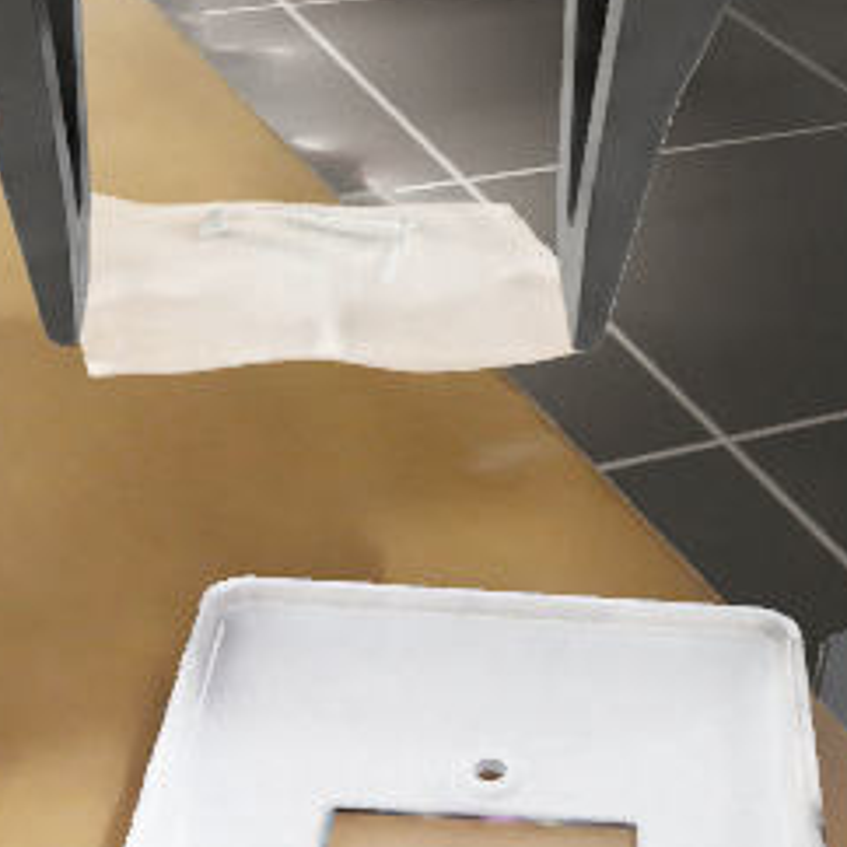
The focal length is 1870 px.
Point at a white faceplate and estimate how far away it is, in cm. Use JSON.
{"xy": [292, 666], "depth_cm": 24.2}
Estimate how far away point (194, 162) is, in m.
0.368
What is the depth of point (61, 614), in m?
0.251
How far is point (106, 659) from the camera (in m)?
0.244
